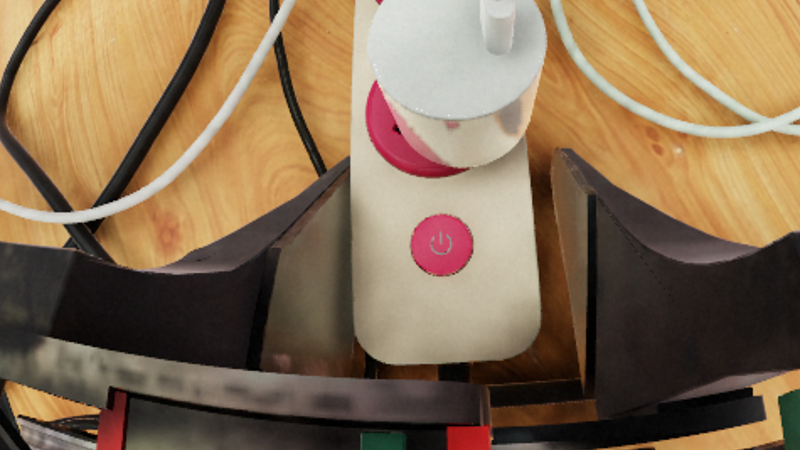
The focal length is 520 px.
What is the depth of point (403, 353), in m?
0.115
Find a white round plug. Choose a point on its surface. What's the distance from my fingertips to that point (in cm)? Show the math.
Where the fingertips would meet: at (457, 138), depth ~ 14.7 cm
White round plug: at (450, 107), depth ~ 9.3 cm
Forward = object depth - fingertip depth = 9.3 - 14.7 = -5.4 cm
Right of the fingertips ~ 0.0 cm
Down from the fingertips ~ -0.4 cm
Total distance = sqrt(forward**2 + right**2 + down**2) = sqrt((-5.4)**2 + 0.0**2 + (-0.4)**2) = 5.4 cm
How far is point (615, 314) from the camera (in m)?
0.097
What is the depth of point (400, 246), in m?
0.123
